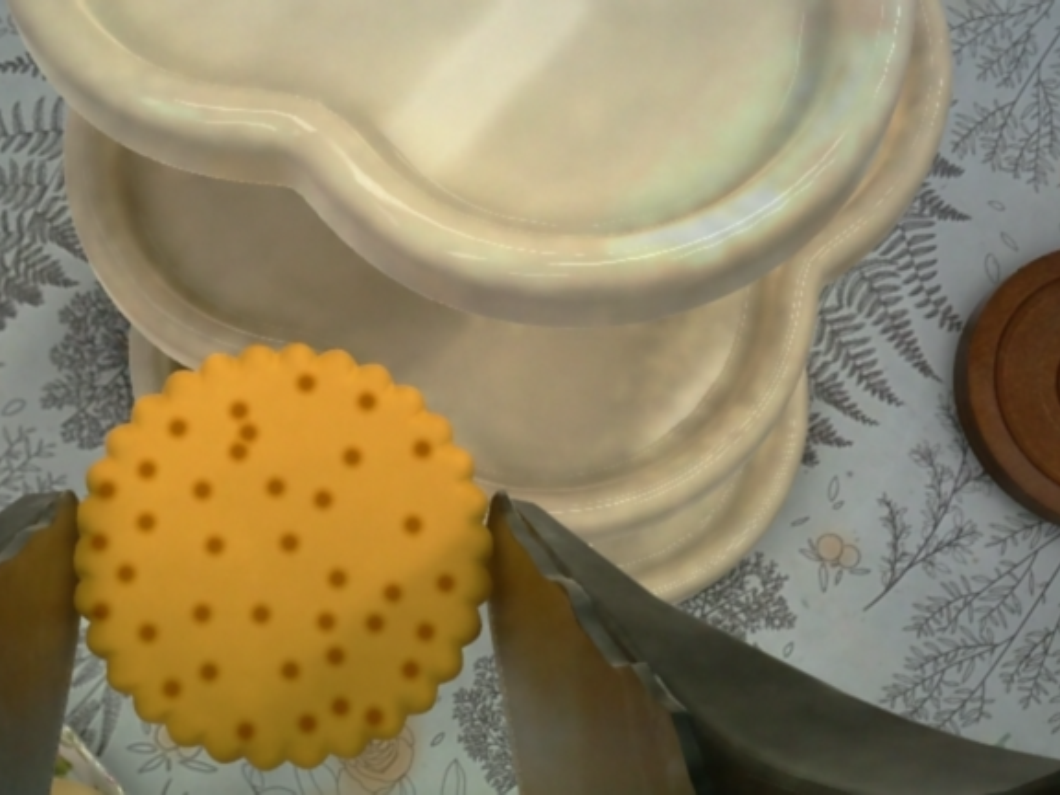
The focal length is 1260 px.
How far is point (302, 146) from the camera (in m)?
0.225
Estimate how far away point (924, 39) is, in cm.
34.2
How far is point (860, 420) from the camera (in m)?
0.477
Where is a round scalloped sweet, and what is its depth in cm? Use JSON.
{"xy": [311, 514], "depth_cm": 14.3}
